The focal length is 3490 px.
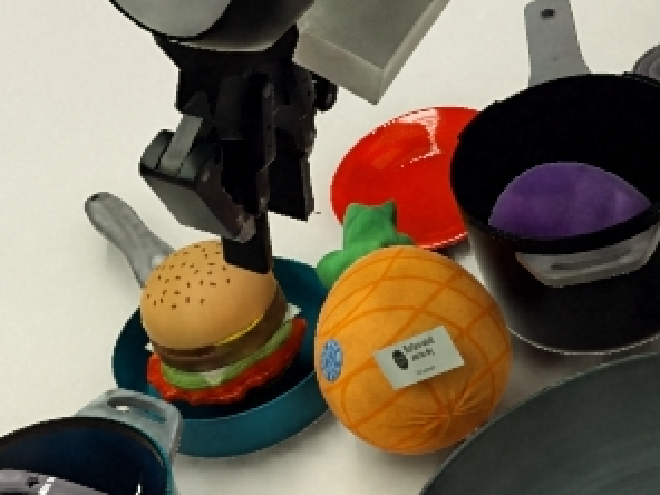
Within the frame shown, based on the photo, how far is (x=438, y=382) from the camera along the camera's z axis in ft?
5.032

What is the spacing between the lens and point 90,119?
1850 millimetres

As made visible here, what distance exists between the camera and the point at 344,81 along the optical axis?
130.7 cm

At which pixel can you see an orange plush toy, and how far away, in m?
(380, 360), 1.532 m

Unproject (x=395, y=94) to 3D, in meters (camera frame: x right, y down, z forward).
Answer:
(0.034, -0.078, 1.795)

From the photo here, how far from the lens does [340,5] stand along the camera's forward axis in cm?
130.8

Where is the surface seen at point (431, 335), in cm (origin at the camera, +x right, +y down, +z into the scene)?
(4.3, 3.8, 149.5)

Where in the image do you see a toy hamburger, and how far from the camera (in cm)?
(195,290), 160.4 cm

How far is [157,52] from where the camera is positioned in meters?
1.880

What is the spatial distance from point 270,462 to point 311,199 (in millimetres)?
170

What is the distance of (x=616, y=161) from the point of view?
1648 mm

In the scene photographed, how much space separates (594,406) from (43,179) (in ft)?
1.303

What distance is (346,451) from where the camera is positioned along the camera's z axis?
5.246 feet

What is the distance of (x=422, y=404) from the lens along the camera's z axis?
5.038 feet
